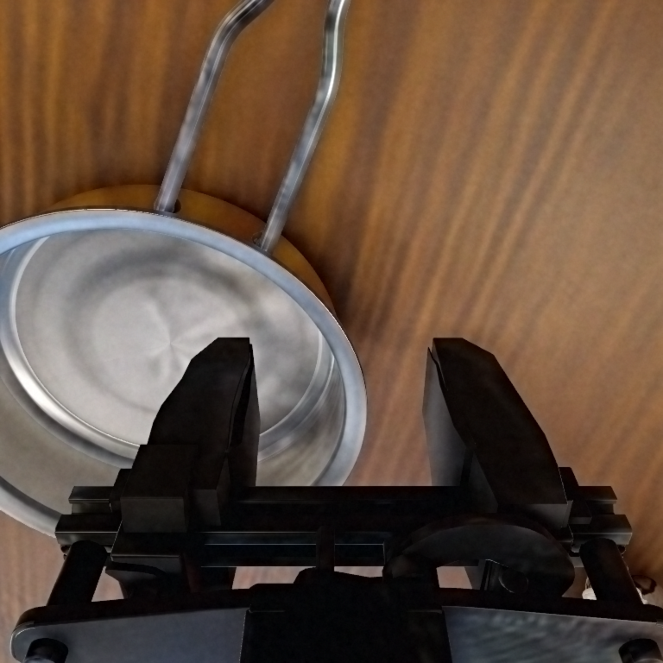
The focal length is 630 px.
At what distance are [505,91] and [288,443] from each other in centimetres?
10.7

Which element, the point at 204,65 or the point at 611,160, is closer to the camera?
the point at 204,65

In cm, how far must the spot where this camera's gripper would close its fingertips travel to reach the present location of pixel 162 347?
5.0

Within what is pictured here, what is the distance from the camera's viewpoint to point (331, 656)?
8.3cm

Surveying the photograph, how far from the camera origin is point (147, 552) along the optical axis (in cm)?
9.9

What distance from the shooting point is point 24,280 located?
0.153m

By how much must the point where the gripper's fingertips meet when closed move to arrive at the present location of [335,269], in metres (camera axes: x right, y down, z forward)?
(-0.002, -0.027, 0.007)

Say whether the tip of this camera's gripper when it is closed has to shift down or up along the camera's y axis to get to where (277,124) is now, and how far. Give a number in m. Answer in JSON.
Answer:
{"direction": "up", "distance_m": 0.056}

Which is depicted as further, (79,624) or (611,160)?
(611,160)

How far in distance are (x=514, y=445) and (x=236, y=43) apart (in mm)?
95

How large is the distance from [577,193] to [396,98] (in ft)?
0.158

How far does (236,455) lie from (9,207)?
0.082 meters

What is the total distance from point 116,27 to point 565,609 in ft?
0.428

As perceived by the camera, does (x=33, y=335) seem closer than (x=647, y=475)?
Yes

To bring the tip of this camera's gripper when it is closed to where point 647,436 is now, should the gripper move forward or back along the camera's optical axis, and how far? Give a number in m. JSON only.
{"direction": "forward", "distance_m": 0.040}

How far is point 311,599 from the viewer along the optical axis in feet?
0.294

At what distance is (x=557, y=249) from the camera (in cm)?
15.3

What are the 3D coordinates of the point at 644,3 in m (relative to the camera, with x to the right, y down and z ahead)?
(0.062, -0.065, 0.124)

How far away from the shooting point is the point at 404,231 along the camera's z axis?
0.150m

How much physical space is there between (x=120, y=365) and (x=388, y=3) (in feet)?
0.359

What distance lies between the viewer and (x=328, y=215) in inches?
5.79

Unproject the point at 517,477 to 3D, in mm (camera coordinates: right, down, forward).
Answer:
(31, 24, 104)

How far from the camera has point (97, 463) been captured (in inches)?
7.05

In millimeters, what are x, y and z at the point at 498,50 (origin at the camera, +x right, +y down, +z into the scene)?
(34, -57, 128)

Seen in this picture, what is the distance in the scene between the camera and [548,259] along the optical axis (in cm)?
15.5

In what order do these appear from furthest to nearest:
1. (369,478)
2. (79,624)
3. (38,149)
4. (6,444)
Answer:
(369,478), (6,444), (38,149), (79,624)

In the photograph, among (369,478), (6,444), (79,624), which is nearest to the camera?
(79,624)
